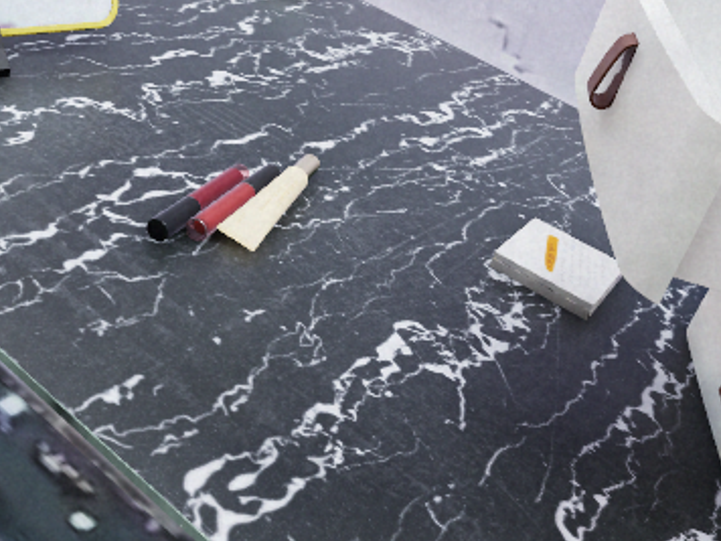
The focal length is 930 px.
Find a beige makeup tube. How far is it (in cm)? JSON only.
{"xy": [252, 217], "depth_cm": 61.1}
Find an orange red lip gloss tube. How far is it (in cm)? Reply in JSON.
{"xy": [231, 203], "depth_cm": 61.2}
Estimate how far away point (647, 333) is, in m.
0.643
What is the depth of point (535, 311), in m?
0.628
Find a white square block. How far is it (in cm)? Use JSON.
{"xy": [574, 272], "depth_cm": 66.0}
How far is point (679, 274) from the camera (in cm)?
37.5
